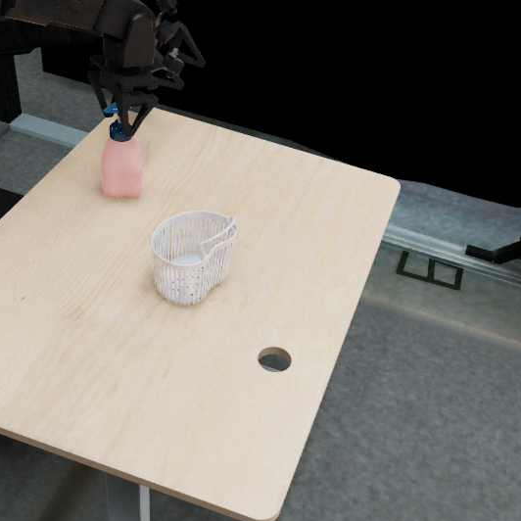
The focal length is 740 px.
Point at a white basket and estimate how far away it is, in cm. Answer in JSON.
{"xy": [188, 265], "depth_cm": 107.5}
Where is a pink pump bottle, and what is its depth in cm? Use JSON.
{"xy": [128, 177], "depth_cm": 127.0}
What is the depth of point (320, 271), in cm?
124.8
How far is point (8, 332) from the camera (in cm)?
105.9
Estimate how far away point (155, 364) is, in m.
1.056
